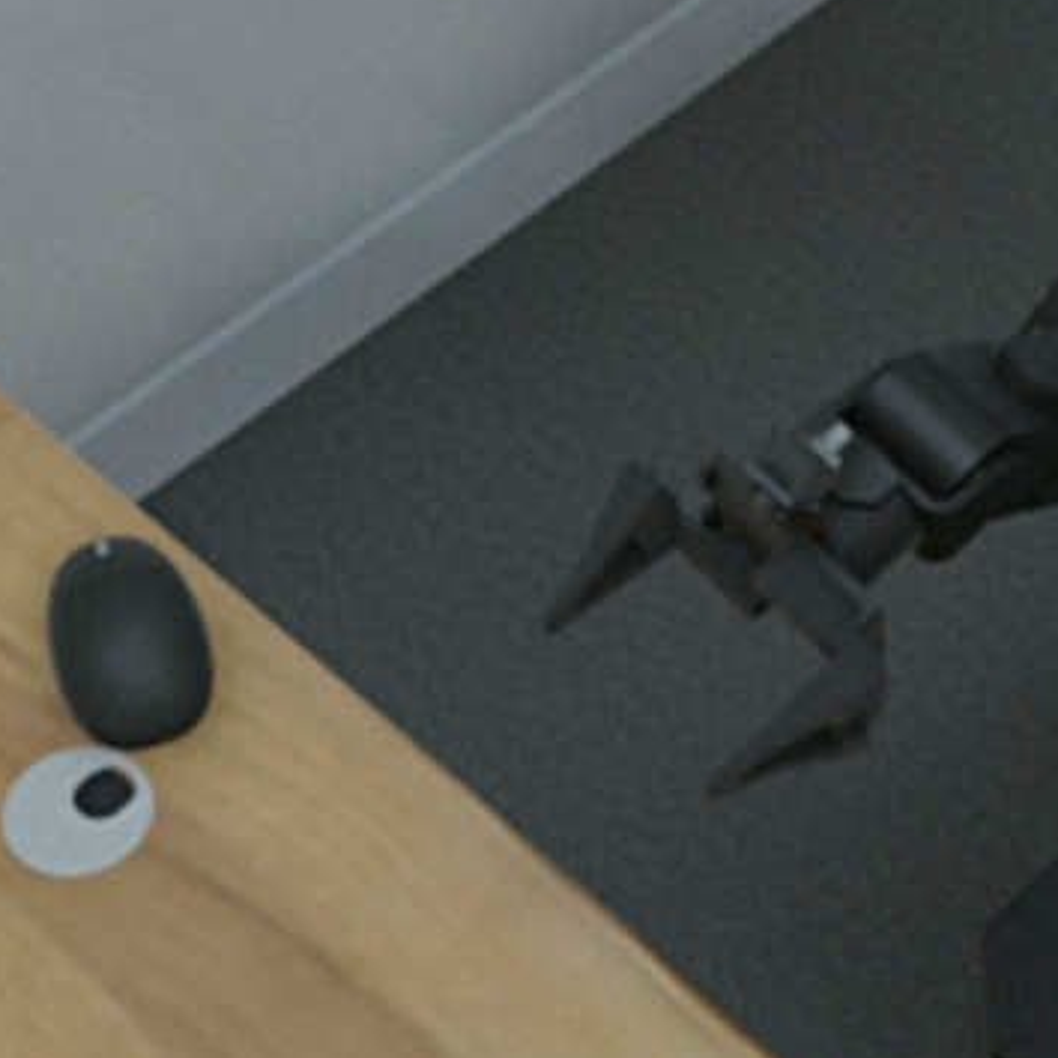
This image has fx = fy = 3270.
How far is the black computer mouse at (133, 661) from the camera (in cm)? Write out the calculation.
True size ≈ 10.7 cm
Opposite edges: (93, 541), (161, 744)
Size in pixels = sqrt((161 - 93)^2 + (744 - 541)^2) = 214 px
Distance = focal length * true size / size in pixels = 3270 * 10.7 / 214 = 163.5 cm
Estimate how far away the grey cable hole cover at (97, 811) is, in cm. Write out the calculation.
True size ≈ 6.8 cm
Opposite edges: (3, 811), (152, 811)
Size in pixels = 152 - 3 = 149 px
Distance = focal length * true size / size in pixels = 3270 * 6.8 / 149 = 149.2 cm
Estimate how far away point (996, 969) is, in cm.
198.9
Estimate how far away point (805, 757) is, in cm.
137.2
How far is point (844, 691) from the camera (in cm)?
133.6
